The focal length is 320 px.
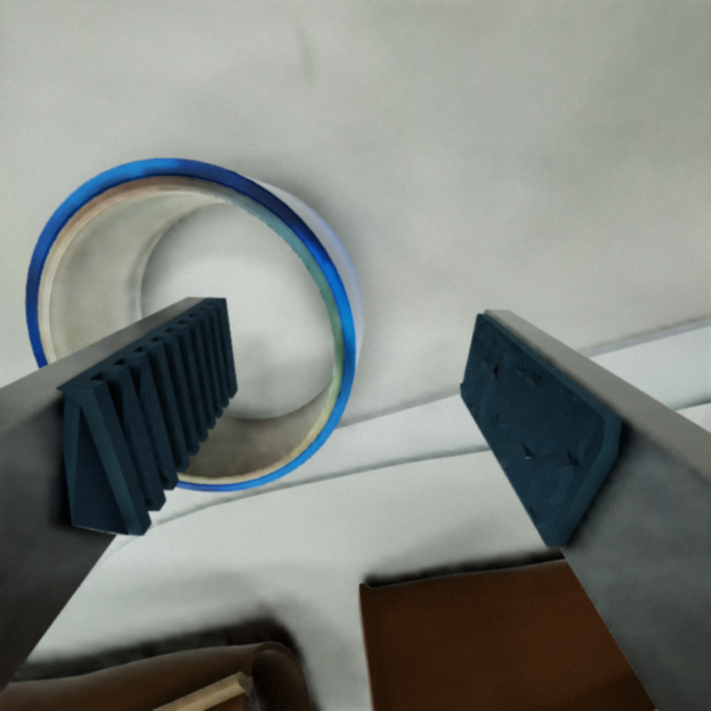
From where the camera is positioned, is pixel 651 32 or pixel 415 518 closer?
pixel 651 32

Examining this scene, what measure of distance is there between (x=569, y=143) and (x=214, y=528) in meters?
0.198

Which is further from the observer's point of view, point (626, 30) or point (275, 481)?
point (275, 481)

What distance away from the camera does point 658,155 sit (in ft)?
0.295

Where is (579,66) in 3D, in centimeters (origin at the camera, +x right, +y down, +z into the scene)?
(5.8, -7.5, 8.2)

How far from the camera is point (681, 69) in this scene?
82mm

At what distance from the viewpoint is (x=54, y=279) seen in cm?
7.7

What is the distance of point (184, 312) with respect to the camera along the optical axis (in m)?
0.061

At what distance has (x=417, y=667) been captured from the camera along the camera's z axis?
0.406 feet

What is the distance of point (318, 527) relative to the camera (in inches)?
5.79

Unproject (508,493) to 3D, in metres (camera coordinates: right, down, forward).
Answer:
(0.065, 0.059, 0.135)

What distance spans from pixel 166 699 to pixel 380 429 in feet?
0.517

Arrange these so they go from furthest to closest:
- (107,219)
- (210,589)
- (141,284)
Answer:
(210,589), (141,284), (107,219)

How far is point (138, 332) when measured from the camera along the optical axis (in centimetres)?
5.1

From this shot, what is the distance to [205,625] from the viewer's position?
18.4cm

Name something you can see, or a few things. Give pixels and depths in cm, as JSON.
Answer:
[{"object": "blue tape roll", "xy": [67, 293], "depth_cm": 8.3}]

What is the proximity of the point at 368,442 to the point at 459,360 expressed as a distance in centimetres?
4.9
